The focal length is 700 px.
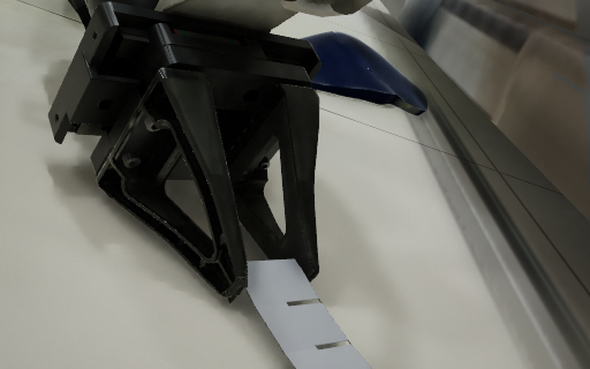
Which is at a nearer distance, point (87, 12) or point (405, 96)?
point (87, 12)

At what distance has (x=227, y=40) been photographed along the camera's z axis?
271 mm

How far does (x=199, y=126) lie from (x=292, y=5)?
51mm

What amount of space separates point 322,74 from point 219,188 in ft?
1.11

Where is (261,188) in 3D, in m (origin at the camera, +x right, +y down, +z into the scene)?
(-0.015, 0.002, 0.307)

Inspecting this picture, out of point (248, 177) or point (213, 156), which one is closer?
point (213, 156)

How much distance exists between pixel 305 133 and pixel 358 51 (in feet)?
1.16

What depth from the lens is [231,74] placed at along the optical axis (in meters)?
0.26

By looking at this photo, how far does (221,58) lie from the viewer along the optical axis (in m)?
0.26

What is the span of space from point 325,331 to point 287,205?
0.05m

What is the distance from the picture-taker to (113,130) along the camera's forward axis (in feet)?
0.87

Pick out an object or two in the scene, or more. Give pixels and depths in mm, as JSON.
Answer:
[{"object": "white slotted strip", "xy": [307, 325], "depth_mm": 236}]

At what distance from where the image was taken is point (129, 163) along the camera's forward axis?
0.26 m

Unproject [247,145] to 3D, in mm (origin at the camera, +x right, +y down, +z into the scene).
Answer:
(-20, -16, 290)

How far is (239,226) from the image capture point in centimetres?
23.8

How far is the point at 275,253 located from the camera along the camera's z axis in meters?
0.27

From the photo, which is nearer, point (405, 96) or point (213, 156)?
point (213, 156)

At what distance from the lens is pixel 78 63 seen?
0.26 metres
